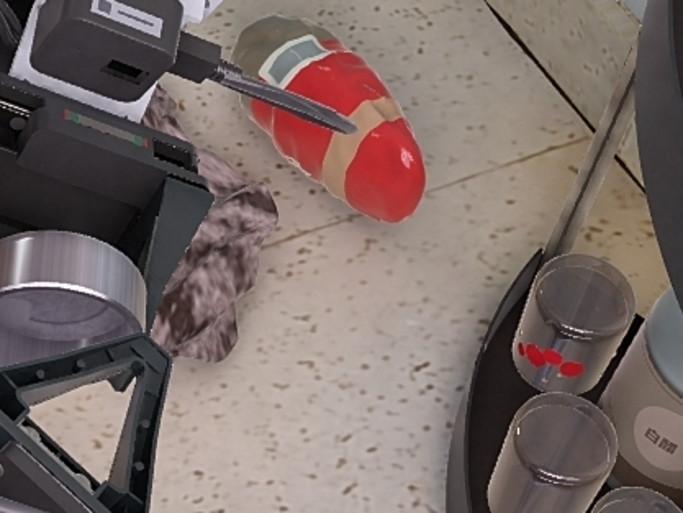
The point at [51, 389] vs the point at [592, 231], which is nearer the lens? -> point at [51, 389]
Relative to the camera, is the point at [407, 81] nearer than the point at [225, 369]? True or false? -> false
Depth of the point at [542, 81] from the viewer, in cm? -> 111.1
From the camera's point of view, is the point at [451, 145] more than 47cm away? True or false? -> true
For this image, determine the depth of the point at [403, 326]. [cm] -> 96.9
